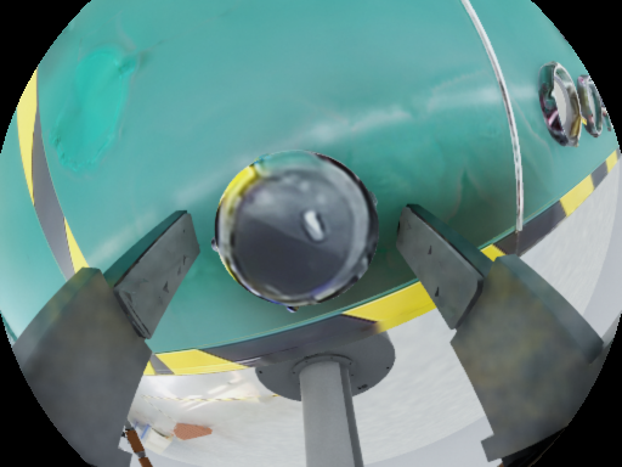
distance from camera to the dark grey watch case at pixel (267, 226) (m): 0.059
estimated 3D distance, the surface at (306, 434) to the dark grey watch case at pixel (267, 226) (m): 0.711
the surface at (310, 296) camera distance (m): 0.067
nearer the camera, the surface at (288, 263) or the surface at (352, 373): surface at (288, 263)
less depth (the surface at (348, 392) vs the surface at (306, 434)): surface at (306, 434)
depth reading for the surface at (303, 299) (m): 0.068
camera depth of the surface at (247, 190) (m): 0.055
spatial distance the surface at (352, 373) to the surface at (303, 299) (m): 0.849
